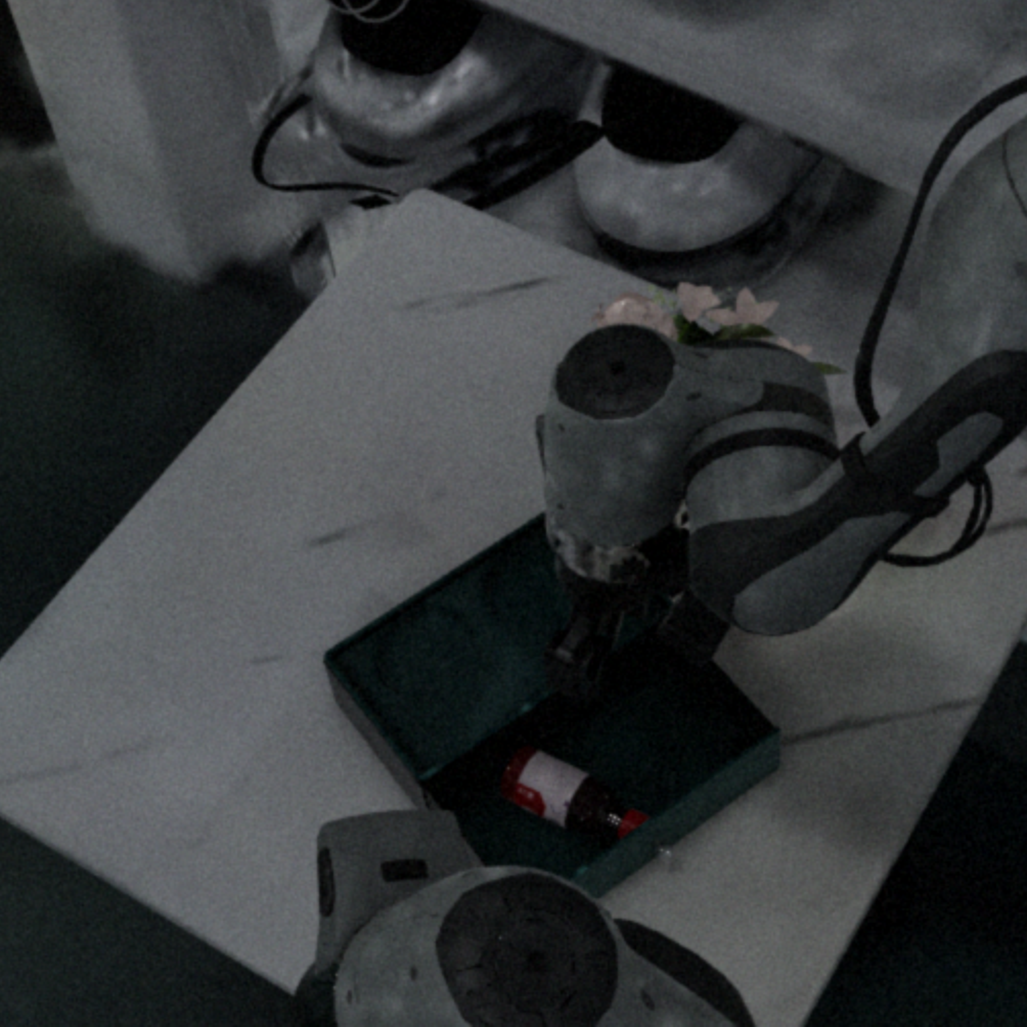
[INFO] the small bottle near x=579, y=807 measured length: 0.1 metres
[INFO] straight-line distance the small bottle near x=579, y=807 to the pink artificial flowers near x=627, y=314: 0.4 metres
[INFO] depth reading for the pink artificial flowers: 1.7 metres
